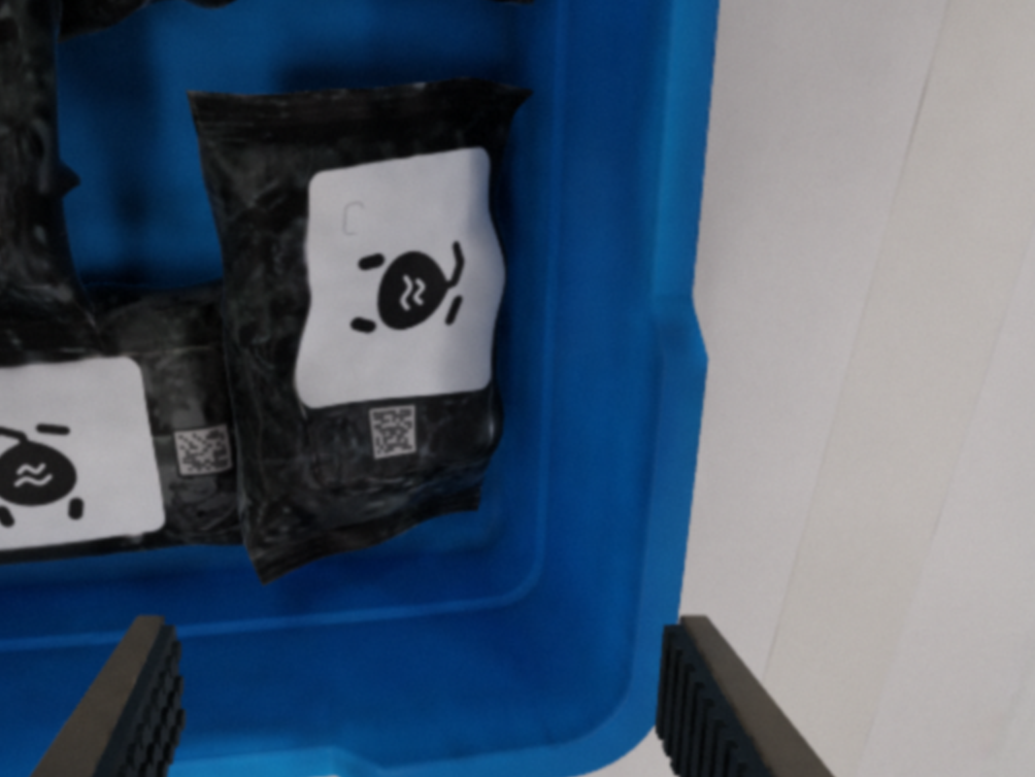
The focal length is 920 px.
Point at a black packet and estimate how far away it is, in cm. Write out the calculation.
Position in the image: (324, 433)
Opposite edges: (223, 338), (502, 303)
Size in pixels = √((502 - 223)² + (338 - 303)²) = 281 px
Physical size ≈ 7.4 cm
Depth = focal length × physical size / size in pixels = 920 × 7.4 / 281 = 24.2 cm
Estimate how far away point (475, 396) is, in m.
0.257
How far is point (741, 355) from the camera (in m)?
0.291
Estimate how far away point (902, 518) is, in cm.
31.9
